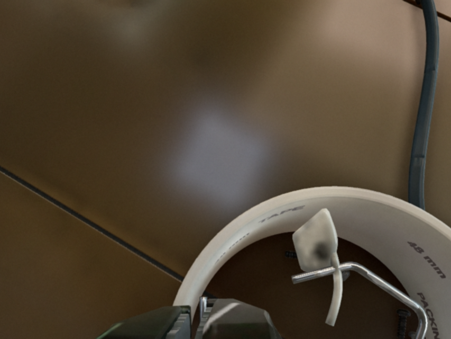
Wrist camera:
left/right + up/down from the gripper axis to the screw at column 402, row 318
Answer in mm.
right: 63 millimeters, down: 37 millimeters

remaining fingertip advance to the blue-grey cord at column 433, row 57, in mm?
about 105 millimeters

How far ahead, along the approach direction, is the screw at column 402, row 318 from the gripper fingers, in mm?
about 64 millimeters

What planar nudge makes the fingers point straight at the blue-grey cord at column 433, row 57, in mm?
right: 84 millimeters, up: 49 millimeters

